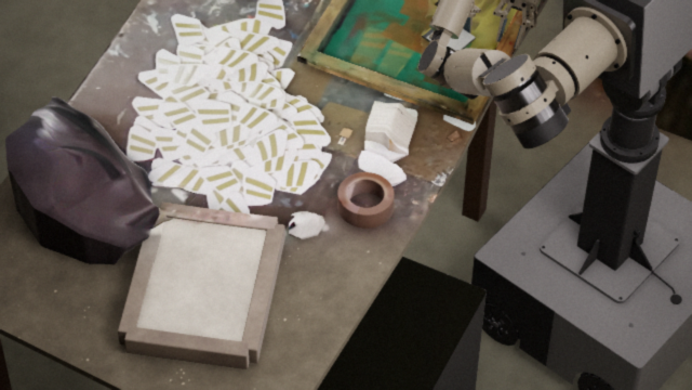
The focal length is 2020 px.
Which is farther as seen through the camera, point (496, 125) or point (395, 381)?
point (496, 125)

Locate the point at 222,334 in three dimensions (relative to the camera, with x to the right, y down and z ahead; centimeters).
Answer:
(-25.2, 28.3, 412.0)

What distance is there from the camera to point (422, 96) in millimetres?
4541

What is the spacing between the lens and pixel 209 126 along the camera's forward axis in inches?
177.62

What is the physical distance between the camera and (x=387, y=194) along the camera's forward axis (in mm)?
4342

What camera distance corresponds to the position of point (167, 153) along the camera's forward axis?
175.74 inches

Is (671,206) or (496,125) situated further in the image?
(496,125)

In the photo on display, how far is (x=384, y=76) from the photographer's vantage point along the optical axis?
4577mm

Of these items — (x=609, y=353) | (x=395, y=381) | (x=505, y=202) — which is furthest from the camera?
(x=505, y=202)

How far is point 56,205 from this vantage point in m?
4.22

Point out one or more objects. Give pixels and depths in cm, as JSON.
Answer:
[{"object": "framed panel", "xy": [178, 282], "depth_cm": 419.9}, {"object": "brown packing tape roll", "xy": [384, 212], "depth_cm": 432.4}]

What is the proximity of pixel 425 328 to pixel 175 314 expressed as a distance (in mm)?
714

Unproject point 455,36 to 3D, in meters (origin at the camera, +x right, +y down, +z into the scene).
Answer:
(0.236, -0.341, 4.358)

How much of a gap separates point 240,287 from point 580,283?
1.08 metres

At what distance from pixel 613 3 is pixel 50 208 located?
124.2 centimetres

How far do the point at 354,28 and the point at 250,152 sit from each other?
443 mm

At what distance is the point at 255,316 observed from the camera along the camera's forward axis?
13.586 ft

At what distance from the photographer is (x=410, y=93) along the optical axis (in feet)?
14.92
